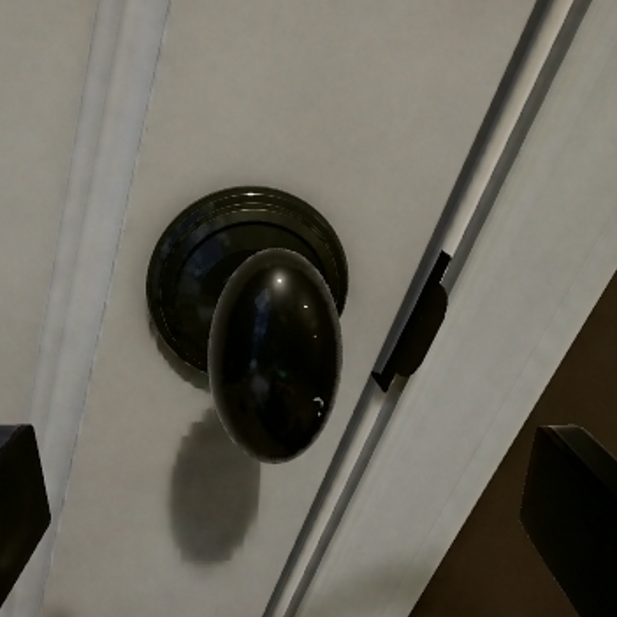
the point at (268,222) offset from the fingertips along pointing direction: 0.072 m
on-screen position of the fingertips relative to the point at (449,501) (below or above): above
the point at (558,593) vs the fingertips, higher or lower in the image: lower
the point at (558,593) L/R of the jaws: right
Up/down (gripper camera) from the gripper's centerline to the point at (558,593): down
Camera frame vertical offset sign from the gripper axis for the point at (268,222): up
